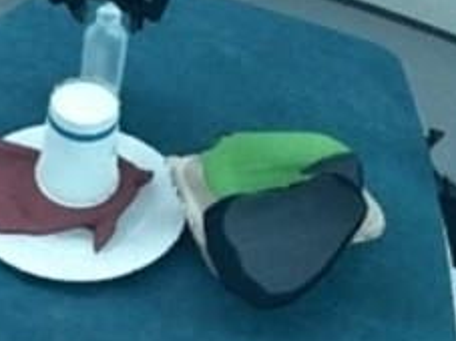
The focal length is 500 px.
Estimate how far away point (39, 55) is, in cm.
65.4
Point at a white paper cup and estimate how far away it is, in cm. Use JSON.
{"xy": [81, 135], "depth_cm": 34.9}
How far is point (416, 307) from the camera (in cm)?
41.2
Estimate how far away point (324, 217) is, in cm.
37.7
